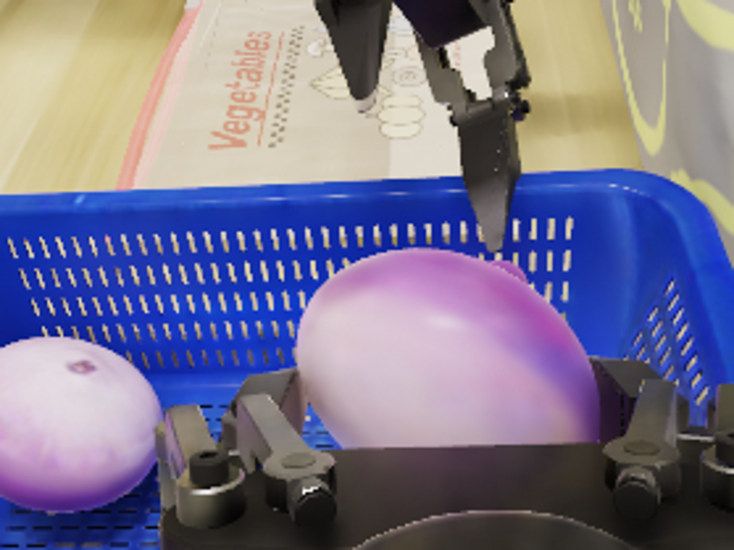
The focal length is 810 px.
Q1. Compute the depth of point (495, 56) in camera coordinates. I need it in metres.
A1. Roughly 0.310 metres

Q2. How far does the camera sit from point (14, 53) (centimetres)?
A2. Roughly 63.1 centimetres

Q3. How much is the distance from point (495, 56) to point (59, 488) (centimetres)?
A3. Roughly 23.7 centimetres

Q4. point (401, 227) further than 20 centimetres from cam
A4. Yes

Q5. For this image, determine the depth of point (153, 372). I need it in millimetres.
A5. Roughly 402 millimetres

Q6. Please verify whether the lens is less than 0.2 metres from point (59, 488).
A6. No

